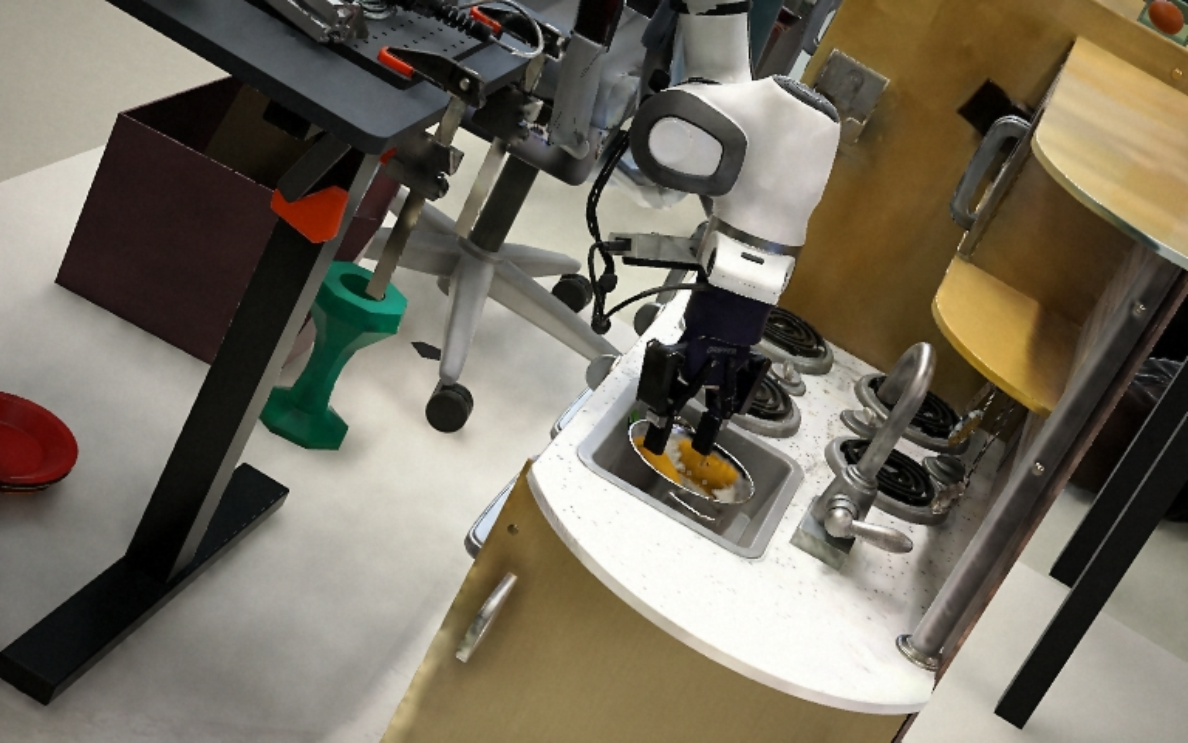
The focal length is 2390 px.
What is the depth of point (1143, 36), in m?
2.423
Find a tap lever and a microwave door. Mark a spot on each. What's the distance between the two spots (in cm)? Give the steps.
Tap lever: at (885, 536), depth ≈ 208.5 cm
Microwave door: at (1017, 130), depth ≈ 219.1 cm
Offset across the image ≈ 38.8 cm
Depth offset = 219.1 - 208.5 = 10.6 cm
Straight-line distance = √(offset across the image² + depth offset²) = √(38.8² + 10.6²) = 40.2 cm
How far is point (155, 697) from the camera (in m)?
2.487
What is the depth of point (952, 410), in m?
2.544
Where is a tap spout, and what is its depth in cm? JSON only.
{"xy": [921, 372], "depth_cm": 209.7}
